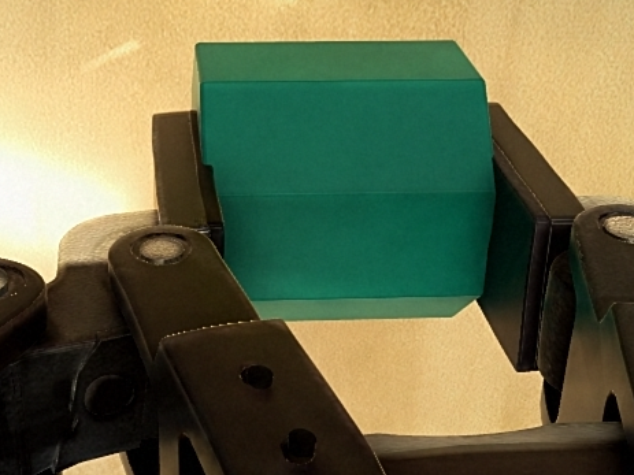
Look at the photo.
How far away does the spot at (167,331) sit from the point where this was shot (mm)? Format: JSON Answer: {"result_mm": 105}
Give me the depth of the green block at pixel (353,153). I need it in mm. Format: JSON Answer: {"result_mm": 145}
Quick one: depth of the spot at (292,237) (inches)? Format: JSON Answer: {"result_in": 5.7}
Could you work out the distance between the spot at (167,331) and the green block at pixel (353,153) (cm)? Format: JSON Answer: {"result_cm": 4.8}
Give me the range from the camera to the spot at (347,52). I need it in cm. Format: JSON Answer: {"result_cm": 15.7}
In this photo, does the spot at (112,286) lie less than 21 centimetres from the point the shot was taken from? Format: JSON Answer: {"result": true}
